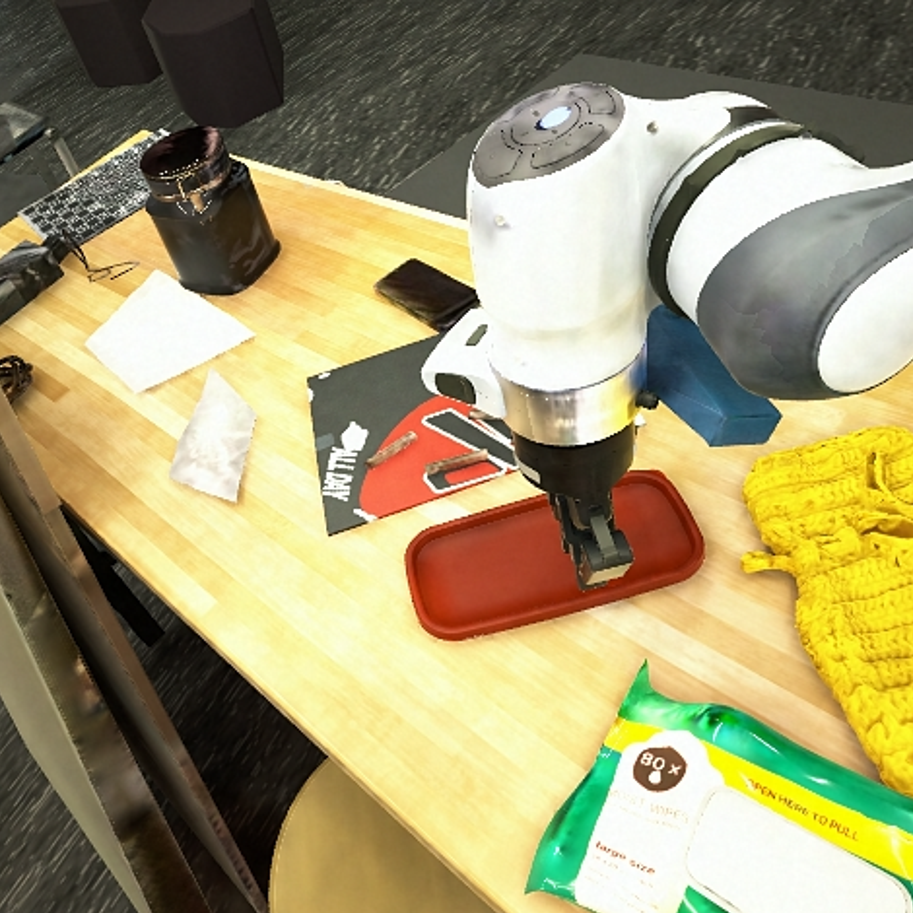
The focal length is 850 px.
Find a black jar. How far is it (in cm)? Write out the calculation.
Position in the image: (187, 173)
Opposite edges: (172, 134), (242, 291)
Size in the image = √((242 - 172)² + (291 - 134)²) = 172 px
Physical size ≈ 20.6 cm
Depth = focal length · physical size / size in the image = 850 · 20.6 / 172 = 101.8 cm
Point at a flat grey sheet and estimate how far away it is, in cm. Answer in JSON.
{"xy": [218, 428], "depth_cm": 93.8}
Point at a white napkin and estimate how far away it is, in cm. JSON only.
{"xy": [164, 309], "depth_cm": 112.8}
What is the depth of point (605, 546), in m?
0.538
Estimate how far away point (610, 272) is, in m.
0.408
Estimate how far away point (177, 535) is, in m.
0.857
